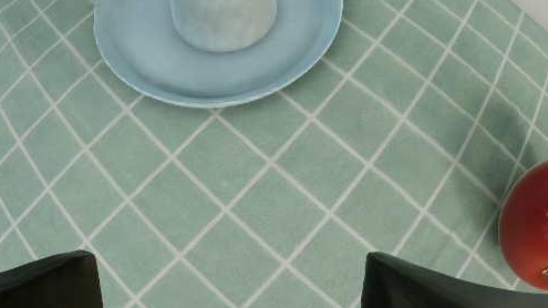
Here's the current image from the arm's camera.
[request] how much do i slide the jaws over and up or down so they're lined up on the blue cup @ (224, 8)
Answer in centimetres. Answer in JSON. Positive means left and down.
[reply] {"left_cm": 0.7, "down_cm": -10.2}
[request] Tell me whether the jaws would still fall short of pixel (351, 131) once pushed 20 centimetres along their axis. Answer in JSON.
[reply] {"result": false}
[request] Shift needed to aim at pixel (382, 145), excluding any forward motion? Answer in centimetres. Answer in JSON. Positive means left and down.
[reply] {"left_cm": -9.2, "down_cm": -2.1}
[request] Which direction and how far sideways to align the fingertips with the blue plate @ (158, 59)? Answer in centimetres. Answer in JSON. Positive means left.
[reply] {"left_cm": 5.3}
